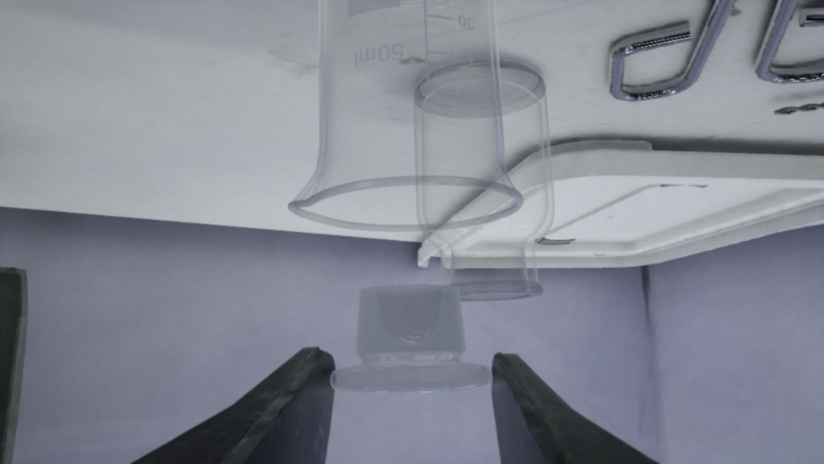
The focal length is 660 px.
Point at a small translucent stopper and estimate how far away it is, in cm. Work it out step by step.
Location: (429, 326)
Endpoints: (411, 284), (411, 392)
Apparent size = 392 - 284 = 108 px
Real size: about 2.3 cm
Depth = focal length * real size / apparent size = 660 * 2.3 / 108 = 14.1 cm
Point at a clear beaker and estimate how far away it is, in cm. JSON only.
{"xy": [393, 143], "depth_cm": 13.0}
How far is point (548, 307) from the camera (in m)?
0.636
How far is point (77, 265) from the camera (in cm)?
41.3
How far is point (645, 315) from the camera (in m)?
0.716
